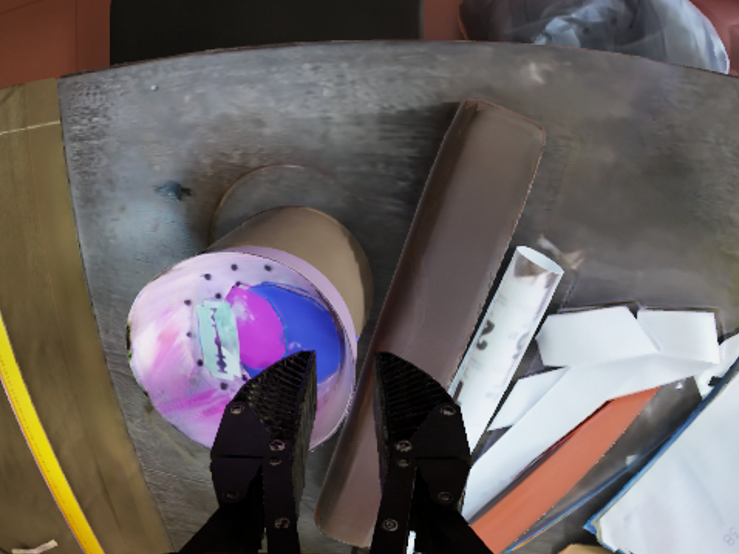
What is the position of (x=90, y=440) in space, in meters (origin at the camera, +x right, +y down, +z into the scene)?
(-0.244, 0.143, 0.391)

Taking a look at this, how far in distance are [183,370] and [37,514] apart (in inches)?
16.14

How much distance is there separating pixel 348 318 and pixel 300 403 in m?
0.058

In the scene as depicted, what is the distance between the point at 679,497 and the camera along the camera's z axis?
29.1cm

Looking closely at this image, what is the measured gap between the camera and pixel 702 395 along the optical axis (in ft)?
0.931

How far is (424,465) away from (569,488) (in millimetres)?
233

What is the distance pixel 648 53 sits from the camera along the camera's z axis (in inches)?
23.75

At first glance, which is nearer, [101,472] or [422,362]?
[422,362]

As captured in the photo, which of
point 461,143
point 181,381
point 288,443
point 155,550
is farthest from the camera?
point 155,550

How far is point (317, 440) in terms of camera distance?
0.227 metres

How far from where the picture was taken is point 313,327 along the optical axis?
9.35 inches

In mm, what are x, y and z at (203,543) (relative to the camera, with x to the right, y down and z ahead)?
(-41, 66, 112)

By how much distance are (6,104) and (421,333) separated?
331 mm

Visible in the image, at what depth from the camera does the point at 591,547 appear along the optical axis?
326 millimetres

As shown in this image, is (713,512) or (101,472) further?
(101,472)

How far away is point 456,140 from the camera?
229mm

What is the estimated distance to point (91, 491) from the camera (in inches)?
16.43
